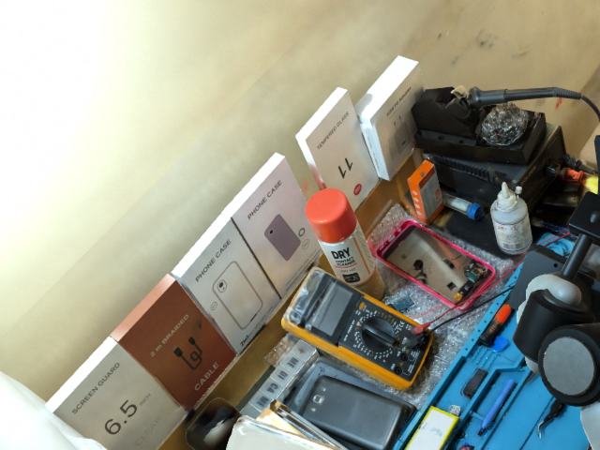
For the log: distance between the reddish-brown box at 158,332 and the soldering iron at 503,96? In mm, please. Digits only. 519
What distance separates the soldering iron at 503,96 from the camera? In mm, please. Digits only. 1009
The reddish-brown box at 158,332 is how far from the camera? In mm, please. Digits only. 904
